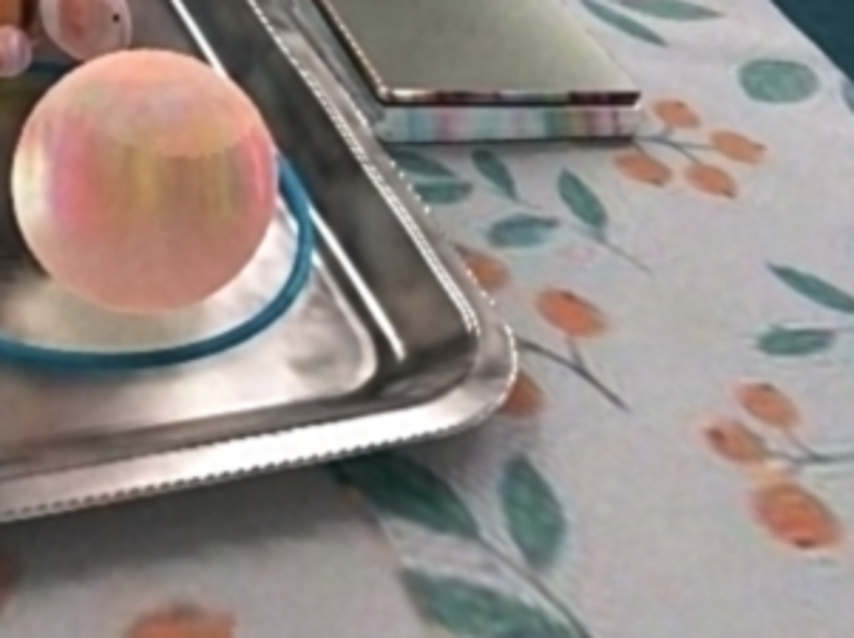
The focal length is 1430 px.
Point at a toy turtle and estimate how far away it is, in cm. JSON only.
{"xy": [95, 21], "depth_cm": 41.2}
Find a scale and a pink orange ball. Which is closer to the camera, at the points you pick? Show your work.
Scale: at (446, 60), depth ~ 46.6 cm
Pink orange ball: at (123, 148), depth ~ 31.4 cm
Depths: 31.4 < 46.6
Closer to the camera: pink orange ball
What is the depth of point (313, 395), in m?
0.345
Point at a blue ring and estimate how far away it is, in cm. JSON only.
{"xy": [256, 321], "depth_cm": 35.7}
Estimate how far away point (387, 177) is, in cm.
40.0
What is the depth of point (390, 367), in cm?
35.8
